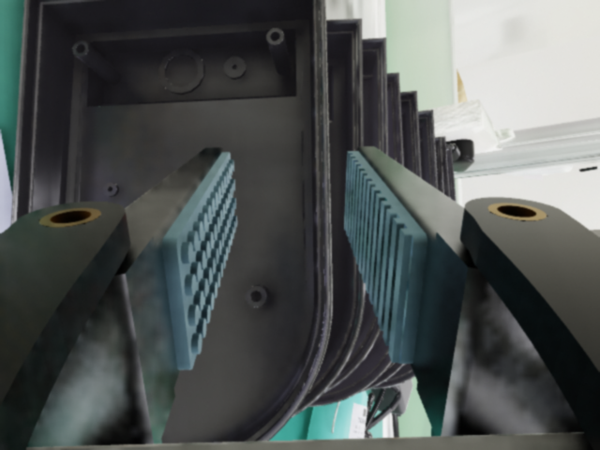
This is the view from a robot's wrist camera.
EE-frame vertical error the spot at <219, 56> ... 35 mm up
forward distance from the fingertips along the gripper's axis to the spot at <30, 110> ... 62 mm
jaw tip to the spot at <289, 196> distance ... 56 mm
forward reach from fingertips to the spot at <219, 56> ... 96 mm
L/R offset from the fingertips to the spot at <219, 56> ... 31 mm left
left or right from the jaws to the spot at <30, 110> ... left
